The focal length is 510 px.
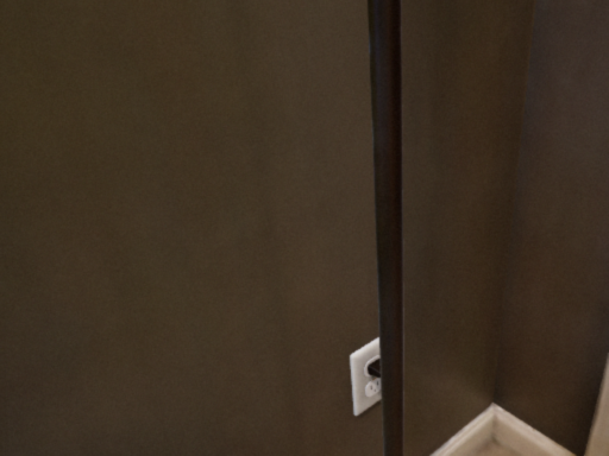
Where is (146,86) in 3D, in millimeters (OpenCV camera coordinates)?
(-122, -110, 395)

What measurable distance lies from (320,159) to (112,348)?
26.7cm

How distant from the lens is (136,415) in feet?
1.61

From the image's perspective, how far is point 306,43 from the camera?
47.0 cm

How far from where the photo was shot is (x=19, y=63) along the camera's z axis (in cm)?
34.0

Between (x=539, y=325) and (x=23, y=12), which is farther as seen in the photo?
(x=539, y=325)

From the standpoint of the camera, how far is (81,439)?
46.3 cm

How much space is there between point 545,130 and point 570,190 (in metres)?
0.09

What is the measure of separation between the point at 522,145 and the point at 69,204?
61.7 centimetres

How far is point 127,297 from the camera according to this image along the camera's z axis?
1.459 ft

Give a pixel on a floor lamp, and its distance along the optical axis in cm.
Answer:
(382, 68), 24.7 cm

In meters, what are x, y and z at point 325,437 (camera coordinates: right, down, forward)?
(0.028, 0.283, 0.691)

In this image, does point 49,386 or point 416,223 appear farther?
point 416,223

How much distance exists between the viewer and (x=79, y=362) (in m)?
0.44

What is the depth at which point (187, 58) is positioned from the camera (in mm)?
408

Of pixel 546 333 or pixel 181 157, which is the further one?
pixel 546 333

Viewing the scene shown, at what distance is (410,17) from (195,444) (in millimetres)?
509

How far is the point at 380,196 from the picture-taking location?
280 mm
